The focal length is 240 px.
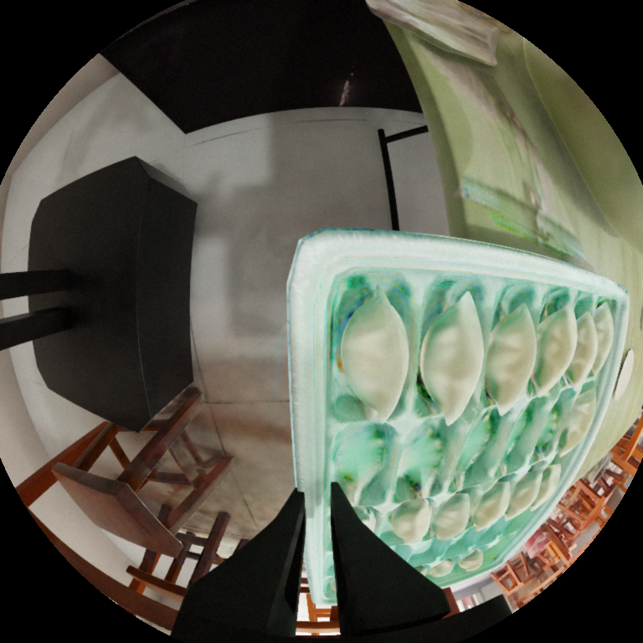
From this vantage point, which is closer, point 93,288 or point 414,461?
point 414,461

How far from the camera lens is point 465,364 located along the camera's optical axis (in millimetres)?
80

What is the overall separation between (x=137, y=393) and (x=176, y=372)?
12.7 centimetres

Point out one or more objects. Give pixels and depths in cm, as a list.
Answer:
- dumpling (554, 343): 8.1 cm
- wooden stool (156, 537): 25.3 cm

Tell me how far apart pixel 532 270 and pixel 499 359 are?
0.139 ft

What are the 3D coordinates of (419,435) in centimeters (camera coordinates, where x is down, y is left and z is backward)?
(6.1, -5.2, -11.0)

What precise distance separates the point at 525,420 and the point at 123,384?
24.60 inches

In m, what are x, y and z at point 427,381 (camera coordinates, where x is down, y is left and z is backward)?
(0.024, -0.043, -0.090)

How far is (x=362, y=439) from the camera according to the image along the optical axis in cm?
11.0

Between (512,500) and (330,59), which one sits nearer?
(512,500)

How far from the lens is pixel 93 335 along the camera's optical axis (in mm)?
361

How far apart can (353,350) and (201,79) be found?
68.1cm

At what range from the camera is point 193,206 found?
498 millimetres

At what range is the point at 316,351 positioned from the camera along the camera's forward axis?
7.6cm

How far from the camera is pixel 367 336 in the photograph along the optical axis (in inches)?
3.23

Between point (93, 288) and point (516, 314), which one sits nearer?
point (516, 314)

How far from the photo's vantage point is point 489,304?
0.085 m

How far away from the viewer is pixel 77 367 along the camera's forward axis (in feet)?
1.232
